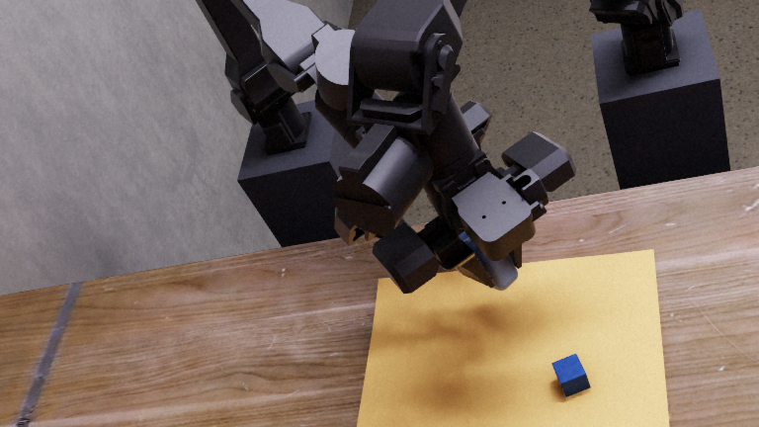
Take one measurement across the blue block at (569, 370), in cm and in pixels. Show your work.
Real size ~ 3.4 cm
Edge pixels: (564, 357), (578, 392)
Size in pixels = sqrt((578 - 564)**2 + (392 - 357)**2) = 38 px
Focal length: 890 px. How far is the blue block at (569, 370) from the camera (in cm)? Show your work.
Distance from the camera = focal length * real size / size in pixels = 890 * 3.4 / 38 = 79.6 cm
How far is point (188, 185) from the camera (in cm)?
192.2
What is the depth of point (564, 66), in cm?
251.1
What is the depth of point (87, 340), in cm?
112.8
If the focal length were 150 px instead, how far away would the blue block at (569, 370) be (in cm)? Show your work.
Distance from the camera = focal length * real size / size in pixels = 150 * 3.4 / 38 = 13.4 cm
